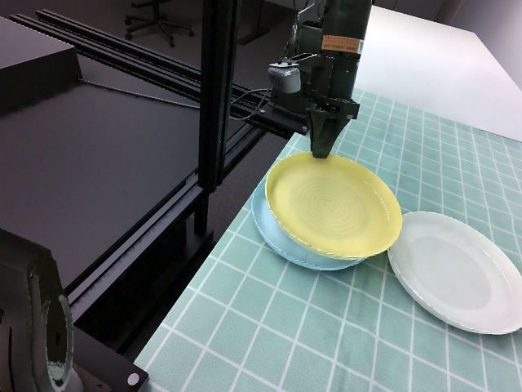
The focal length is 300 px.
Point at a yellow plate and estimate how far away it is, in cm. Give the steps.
Position in the image: (352, 213)
Edges: (268, 174), (397, 239)
Apparent size = √((397 − 268)² + (239 − 174)²) = 144 px
Physical size ≈ 18.5 cm
Depth = focal length × physical size ÷ apparent size = 300 × 18.5 ÷ 144 = 38.5 cm
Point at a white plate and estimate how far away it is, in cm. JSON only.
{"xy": [485, 278], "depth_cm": 41.7}
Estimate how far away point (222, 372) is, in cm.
28.6
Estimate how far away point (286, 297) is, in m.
0.352
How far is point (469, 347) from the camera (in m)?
0.346
